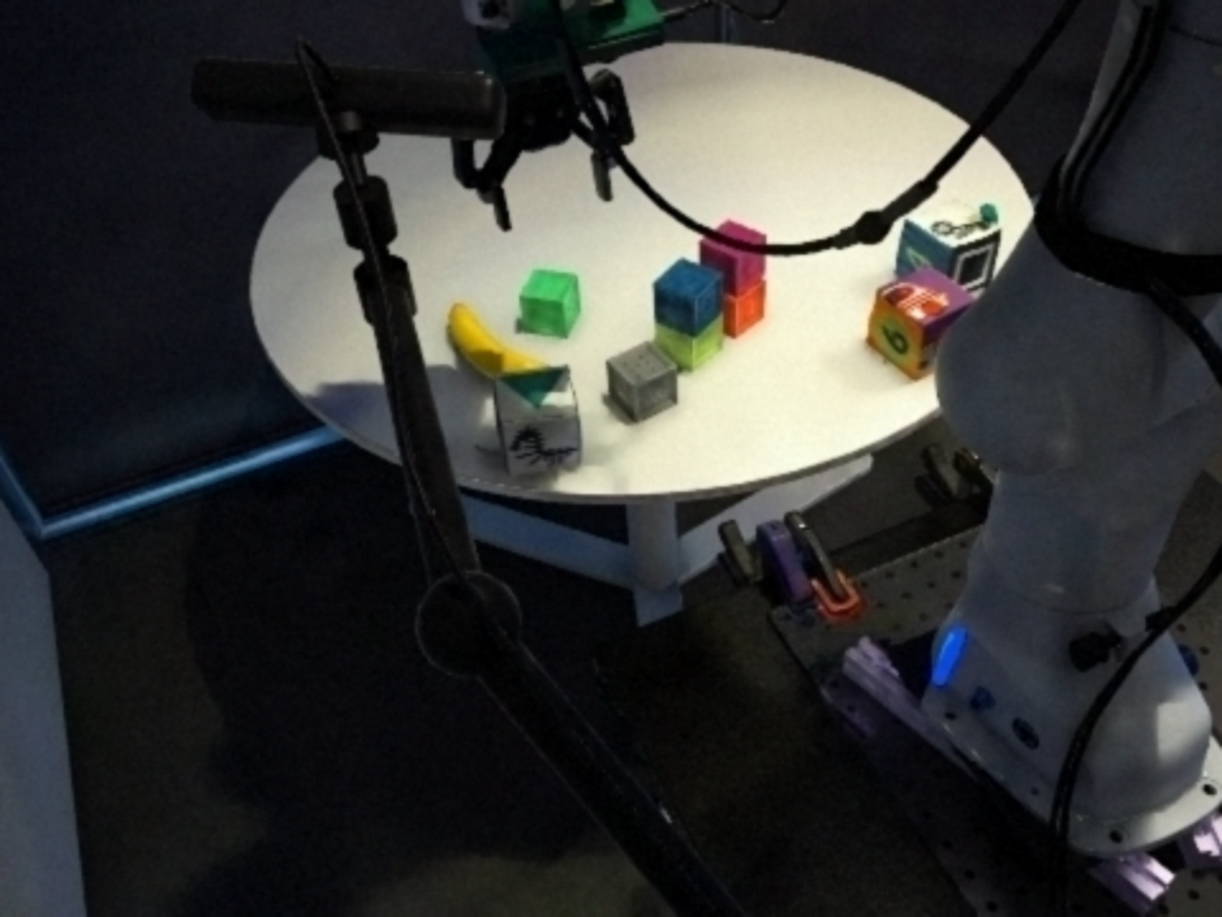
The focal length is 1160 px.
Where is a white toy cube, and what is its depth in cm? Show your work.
Position in the image: (548, 429)
Edge pixels: (520, 369), (531, 473)
Apparent span = √((531 - 520)² + (473 - 369)²) = 105 px
Real span ≈ 10.5 cm
Distance = focal length × real span / apparent span = 1160 × 10.5 / 105 = 116.0 cm
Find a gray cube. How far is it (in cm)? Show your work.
Position in the image: (653, 388)
Edge pixels: (626, 349), (658, 412)
Apparent span = √((658 - 626)² + (412 - 349)²) = 71 px
Real span ≈ 7.5 cm
Distance = focal length × real span / apparent span = 1160 × 7.5 / 71 = 122.5 cm
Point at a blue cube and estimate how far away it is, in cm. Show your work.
Position in the image: (688, 312)
Edge pixels: (674, 330), (699, 265)
Apparent span = √((699 - 674)² + (330 - 265)²) = 70 px
Real span ≈ 7.4 cm
Distance = focal length × real span / apparent span = 1160 × 7.4 / 70 = 122.6 cm
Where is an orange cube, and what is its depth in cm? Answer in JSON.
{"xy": [749, 309], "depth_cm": 131.3}
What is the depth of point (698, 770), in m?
0.907
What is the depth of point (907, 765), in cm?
88.2
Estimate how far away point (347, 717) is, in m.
1.872
